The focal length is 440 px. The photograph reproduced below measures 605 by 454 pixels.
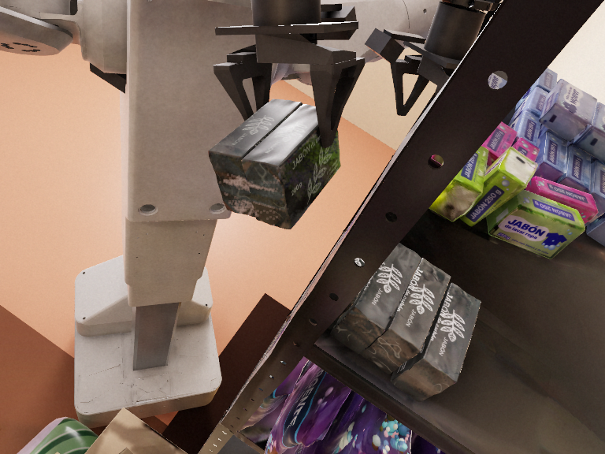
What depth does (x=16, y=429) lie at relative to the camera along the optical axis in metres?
1.583

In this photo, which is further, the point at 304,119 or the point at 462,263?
the point at 462,263

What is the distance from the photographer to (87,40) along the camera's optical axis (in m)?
0.557

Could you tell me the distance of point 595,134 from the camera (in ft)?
2.207

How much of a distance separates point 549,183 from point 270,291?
175.9cm

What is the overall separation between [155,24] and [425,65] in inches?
12.68

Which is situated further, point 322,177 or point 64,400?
point 64,400

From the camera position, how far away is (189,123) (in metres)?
0.619

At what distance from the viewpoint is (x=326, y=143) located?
388 millimetres

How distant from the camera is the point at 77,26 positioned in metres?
0.544

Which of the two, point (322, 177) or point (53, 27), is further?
point (53, 27)

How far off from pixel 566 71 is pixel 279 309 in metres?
1.692

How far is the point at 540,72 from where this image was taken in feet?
0.601

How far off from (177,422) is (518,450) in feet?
5.296

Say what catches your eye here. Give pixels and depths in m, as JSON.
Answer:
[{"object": "blue laundry soap", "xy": [562, 106], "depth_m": 0.678}, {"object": "black soap bar", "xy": [295, 165], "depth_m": 0.355}, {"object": "green laundry soap", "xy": [502, 173], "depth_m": 0.536}]

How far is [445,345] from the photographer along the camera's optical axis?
39.2 cm

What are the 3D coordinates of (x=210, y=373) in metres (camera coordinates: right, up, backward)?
(-0.348, -0.554, -1.662)

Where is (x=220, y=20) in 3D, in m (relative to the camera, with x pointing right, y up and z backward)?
(-0.094, 0.238, -0.507)
